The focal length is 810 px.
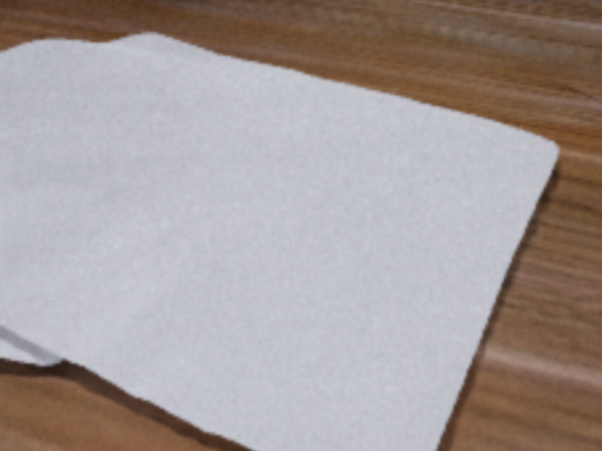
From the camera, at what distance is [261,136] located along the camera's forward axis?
19.5cm

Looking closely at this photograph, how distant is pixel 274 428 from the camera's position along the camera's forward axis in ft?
0.366

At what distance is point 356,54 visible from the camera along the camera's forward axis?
0.998 ft

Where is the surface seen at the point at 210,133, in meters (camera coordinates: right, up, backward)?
(-0.020, 0.021, -0.193)

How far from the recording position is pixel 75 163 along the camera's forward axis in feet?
0.566

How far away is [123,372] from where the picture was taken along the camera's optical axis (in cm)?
12.0

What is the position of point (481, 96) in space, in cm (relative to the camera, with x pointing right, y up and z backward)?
(6.0, 4.2, -26.7)

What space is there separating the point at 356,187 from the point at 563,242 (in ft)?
0.154

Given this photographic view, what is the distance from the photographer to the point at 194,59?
9.72 inches

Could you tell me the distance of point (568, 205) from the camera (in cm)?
19.2

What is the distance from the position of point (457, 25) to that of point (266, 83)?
0.161 metres

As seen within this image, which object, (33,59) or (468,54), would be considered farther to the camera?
(468,54)

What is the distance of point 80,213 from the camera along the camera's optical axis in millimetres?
156

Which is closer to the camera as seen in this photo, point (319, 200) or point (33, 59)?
point (319, 200)

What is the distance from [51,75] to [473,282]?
4.66 inches

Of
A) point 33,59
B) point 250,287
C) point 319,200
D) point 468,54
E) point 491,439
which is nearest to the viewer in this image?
point 491,439
